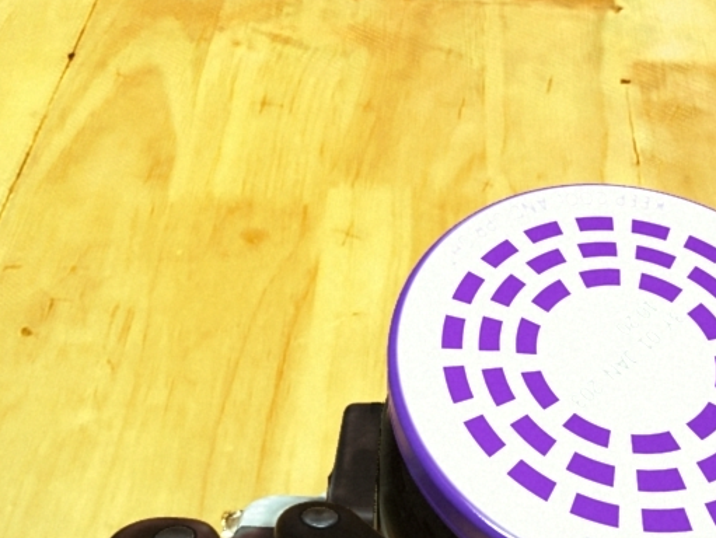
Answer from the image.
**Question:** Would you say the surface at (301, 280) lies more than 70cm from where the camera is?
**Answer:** No

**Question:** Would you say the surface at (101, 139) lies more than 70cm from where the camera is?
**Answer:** No

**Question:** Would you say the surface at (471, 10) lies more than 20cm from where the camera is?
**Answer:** Yes

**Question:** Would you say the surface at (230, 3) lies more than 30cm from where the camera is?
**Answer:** Yes

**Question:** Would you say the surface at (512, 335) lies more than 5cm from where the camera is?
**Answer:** Yes

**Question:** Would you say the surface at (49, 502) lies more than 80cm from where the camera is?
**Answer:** No

